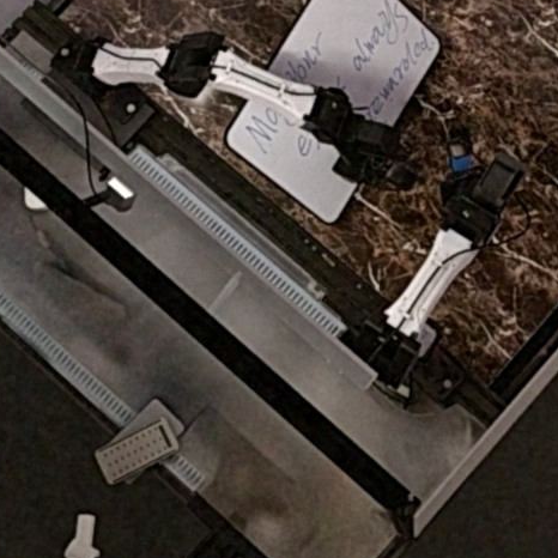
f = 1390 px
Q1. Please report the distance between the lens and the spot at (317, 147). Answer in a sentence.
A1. The camera is 8.3 feet from the spot at (317, 147).

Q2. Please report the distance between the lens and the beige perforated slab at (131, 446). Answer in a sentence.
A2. It's about 8.3 feet away.

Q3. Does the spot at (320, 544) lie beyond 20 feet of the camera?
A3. No.

